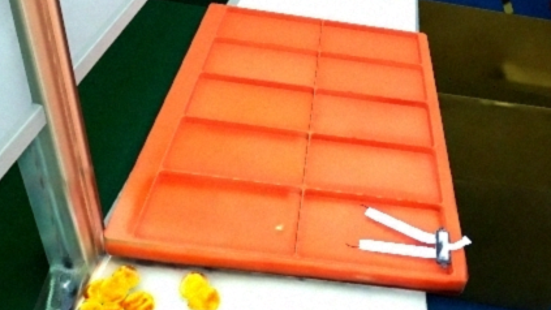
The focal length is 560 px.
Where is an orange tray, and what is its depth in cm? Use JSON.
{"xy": [319, 113], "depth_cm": 79.9}
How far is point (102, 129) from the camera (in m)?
0.747
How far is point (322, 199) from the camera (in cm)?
67.1
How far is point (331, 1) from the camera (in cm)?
111.4
